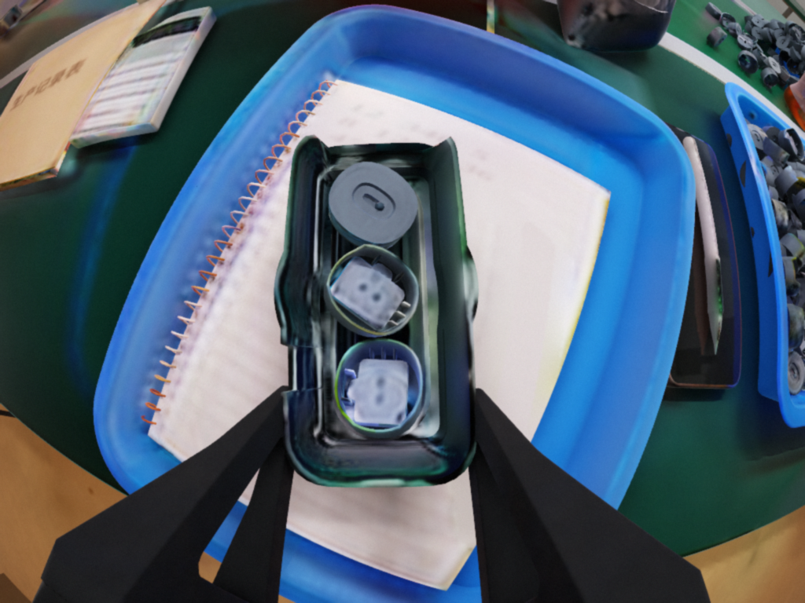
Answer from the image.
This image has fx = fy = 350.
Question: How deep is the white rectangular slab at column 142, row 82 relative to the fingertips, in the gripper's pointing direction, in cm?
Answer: 14.7 centimetres

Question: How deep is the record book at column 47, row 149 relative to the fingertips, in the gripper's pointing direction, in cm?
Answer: 12.4 centimetres

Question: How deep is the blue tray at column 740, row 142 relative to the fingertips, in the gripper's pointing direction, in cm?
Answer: 12.2 centimetres

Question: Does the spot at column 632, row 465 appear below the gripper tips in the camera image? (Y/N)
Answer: Y

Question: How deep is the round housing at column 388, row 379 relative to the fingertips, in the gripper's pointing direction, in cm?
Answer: 0.7 centimetres

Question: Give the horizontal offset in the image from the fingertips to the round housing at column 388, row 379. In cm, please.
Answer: right: 0.2 centimetres

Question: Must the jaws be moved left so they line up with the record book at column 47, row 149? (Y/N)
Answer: Y

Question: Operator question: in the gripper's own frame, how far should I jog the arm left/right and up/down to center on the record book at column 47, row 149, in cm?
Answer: left: 27.5 centimetres, then up: 10.0 centimetres

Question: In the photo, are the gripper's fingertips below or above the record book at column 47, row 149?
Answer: below

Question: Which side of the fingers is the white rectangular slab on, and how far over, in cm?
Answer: left: 17.4 centimetres

